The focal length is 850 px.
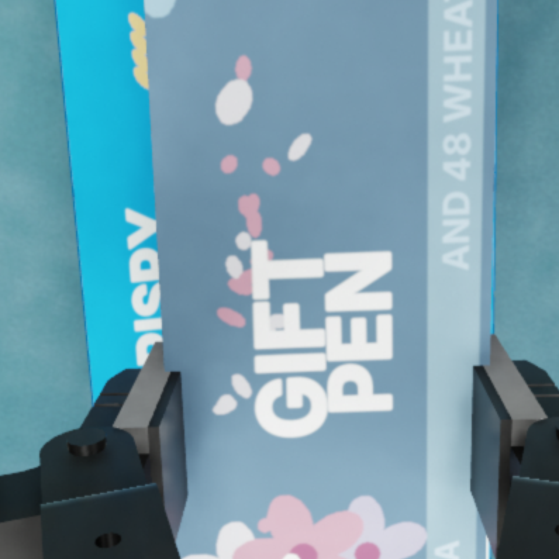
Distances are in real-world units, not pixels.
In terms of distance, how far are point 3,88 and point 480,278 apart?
16.1cm

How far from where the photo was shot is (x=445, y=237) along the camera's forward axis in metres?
0.130

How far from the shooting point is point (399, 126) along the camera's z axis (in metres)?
0.126

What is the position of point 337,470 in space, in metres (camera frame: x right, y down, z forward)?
(0.010, 0.031, 0.142)

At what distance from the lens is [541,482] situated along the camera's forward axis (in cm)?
9.0

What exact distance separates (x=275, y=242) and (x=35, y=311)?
14.6 cm

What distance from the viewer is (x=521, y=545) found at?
7.9 cm

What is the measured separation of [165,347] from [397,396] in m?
0.038

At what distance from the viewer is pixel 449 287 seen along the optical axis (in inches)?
5.21

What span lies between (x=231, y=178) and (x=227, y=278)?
0.016m

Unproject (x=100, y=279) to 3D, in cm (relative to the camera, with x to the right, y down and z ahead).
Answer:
(-4.0, 0.0, 19.1)

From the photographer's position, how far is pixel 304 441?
14.0 centimetres

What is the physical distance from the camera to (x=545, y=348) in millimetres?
260

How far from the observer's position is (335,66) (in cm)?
12.3

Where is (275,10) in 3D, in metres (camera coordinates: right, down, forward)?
(-0.001, -0.039, 0.122)

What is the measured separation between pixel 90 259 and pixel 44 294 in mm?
72

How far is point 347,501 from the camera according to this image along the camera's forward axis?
143mm

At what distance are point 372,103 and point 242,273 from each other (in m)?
0.033
